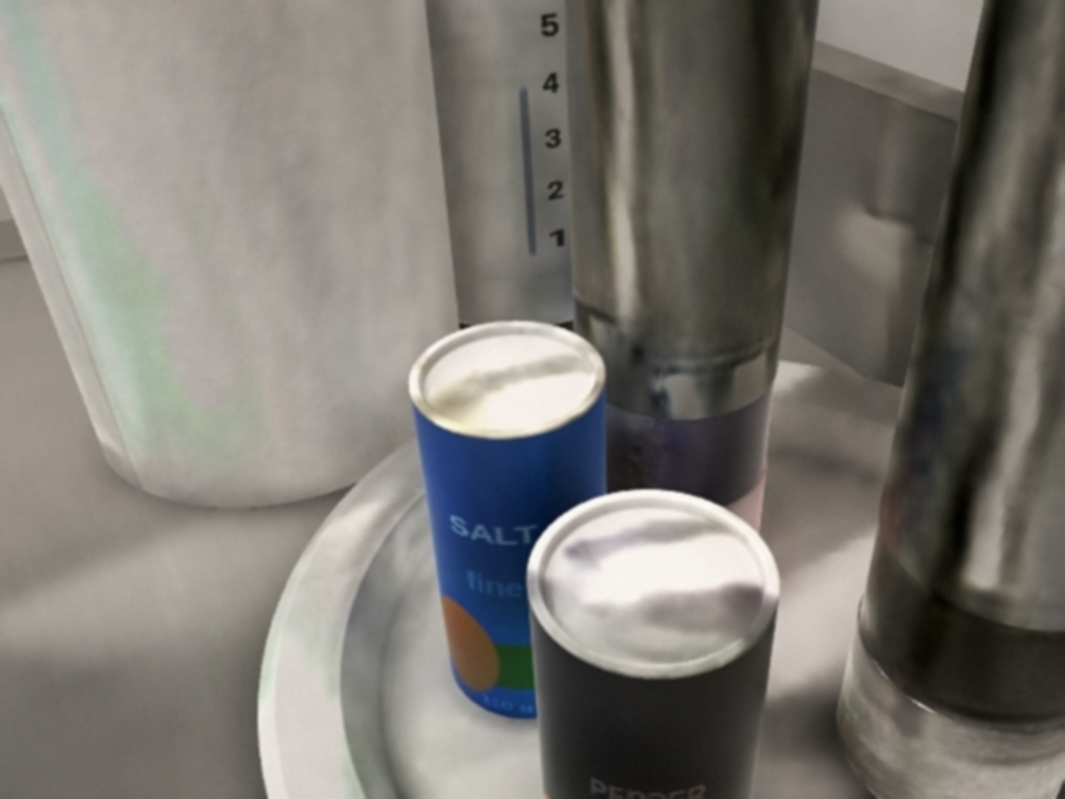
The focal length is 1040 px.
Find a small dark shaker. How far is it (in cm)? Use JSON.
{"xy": [619, 653], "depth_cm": 15.9}
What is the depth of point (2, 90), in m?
0.253
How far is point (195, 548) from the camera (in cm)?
31.0
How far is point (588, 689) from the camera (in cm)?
16.0
